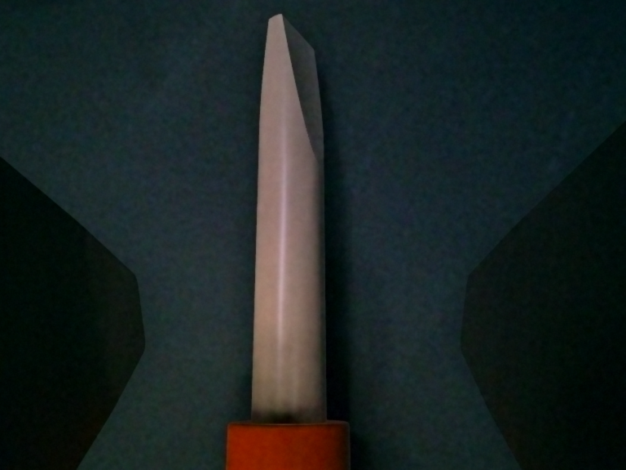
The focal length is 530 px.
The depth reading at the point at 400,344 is 4 inches.
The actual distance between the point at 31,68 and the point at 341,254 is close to 3 inches.
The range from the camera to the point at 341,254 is 4 inches.
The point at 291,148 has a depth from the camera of 4 inches.
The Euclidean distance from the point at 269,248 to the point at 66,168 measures 2 inches.
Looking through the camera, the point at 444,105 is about 5 inches away.
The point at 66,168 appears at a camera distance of 4 inches.
